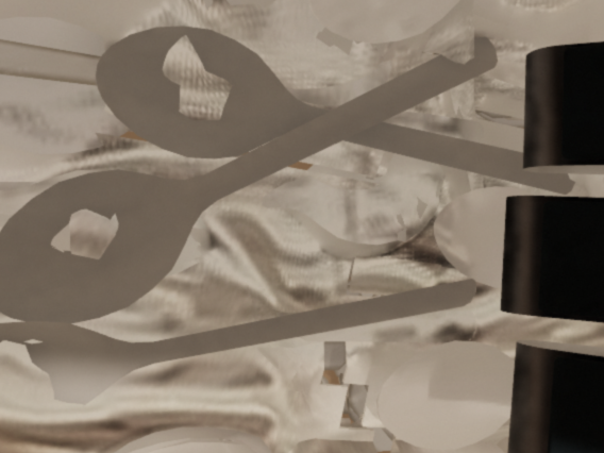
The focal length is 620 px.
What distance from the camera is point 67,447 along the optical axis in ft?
0.397

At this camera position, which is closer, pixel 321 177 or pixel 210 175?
pixel 210 175

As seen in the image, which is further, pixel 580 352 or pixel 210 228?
pixel 210 228

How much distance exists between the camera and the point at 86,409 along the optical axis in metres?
0.129

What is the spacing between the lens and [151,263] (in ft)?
0.424

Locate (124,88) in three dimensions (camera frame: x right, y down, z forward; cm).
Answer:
(-3.7, -2.9, 13.1)

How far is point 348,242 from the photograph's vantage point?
0.167m

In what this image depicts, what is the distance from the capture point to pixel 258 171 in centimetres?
13.4

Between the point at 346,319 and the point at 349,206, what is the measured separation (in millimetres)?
32

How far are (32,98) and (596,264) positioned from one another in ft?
0.395

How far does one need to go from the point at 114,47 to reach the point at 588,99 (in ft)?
0.312

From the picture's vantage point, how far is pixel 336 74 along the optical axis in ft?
0.482

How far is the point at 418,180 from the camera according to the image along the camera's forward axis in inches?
6.50

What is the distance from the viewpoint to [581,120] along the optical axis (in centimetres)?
11.7

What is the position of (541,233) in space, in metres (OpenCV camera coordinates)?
(0.048, 0.001, 0.122)

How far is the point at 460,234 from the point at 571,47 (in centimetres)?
6.2
